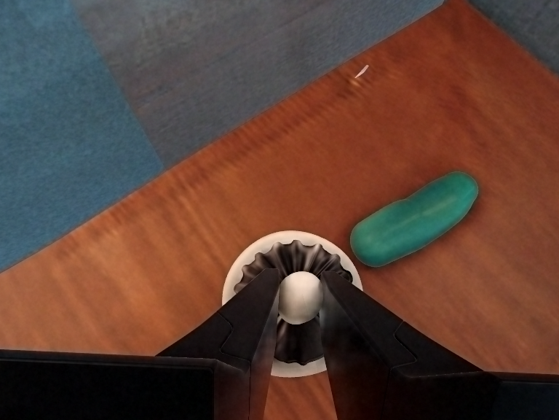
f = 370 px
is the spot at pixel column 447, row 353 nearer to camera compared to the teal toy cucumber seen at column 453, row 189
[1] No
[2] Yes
[2] Yes
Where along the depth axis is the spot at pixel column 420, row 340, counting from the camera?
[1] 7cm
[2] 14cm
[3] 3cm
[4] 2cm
[1] 7cm
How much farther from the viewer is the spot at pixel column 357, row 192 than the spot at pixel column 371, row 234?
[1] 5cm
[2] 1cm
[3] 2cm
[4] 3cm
[4] 3cm
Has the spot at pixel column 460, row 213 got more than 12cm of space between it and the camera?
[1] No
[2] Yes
[2] Yes
